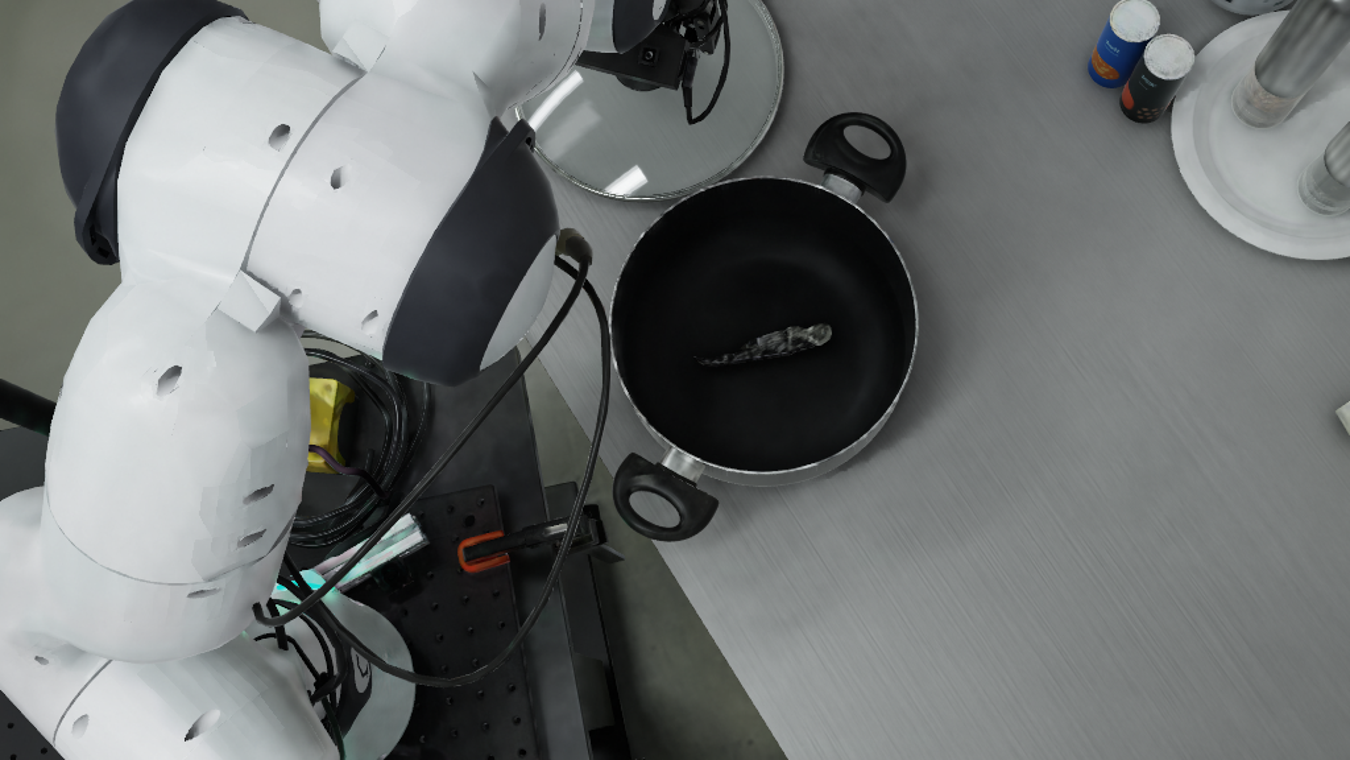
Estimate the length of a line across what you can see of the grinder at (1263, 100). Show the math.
True size ≈ 4.9 cm
Opposite edges: (1239, 83), (1286, 116)
Size in the image = √((1286 − 1239)² + (116 − 83)²) = 57 px
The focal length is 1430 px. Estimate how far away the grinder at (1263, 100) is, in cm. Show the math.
Depth = focal length × true size ÷ size in the image = 1430 × 4.9 ÷ 57 = 122.9 cm
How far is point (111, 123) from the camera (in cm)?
57.0
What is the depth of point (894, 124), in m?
1.265
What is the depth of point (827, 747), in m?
1.145
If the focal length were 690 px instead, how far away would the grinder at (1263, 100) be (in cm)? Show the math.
Depth = focal length × true size ÷ size in the image = 690 × 4.9 ÷ 57 = 59.3 cm
